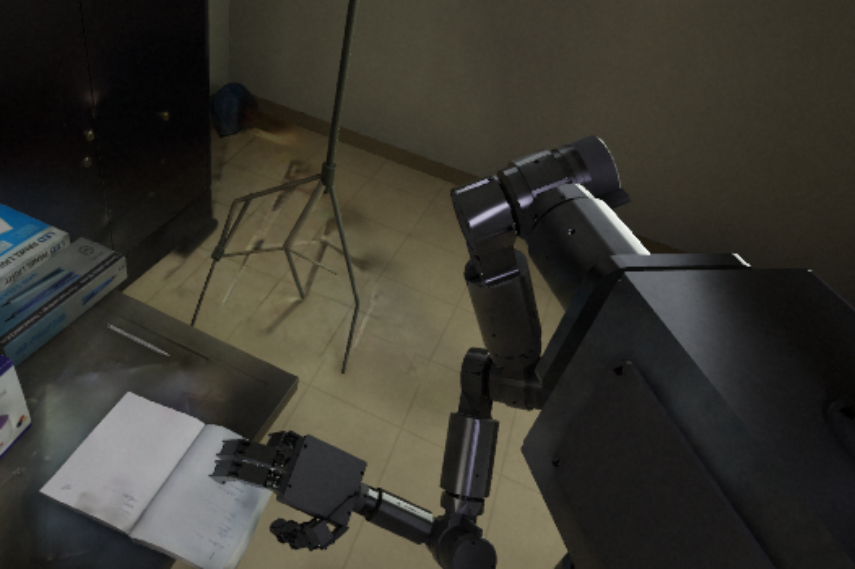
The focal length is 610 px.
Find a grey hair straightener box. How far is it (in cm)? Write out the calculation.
Location: (52, 291)
Endpoints: (26, 274), (63, 328)
Size in pixels = sqrt((63 - 26)**2 + (328 - 274)**2) = 65 px
Physical size ~ 12.5 cm
Distance from the camera = focal length * physical size / size in pixels = 610 * 12.5 / 65 = 117.3 cm
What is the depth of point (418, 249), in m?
2.643
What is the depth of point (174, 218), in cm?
229.9
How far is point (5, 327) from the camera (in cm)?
102.8
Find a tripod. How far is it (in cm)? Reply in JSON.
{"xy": [327, 168], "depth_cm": 167.3}
